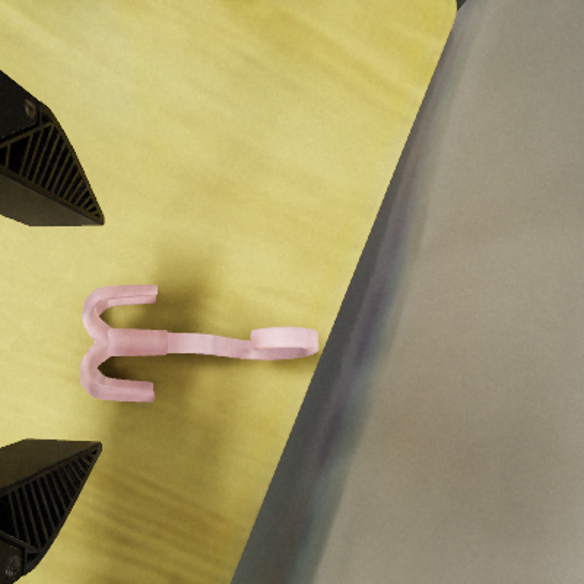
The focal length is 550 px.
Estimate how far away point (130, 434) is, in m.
0.28
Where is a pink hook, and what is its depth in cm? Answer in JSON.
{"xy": [104, 339], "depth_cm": 25.2}
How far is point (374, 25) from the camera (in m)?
0.34
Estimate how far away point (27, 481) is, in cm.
13.8
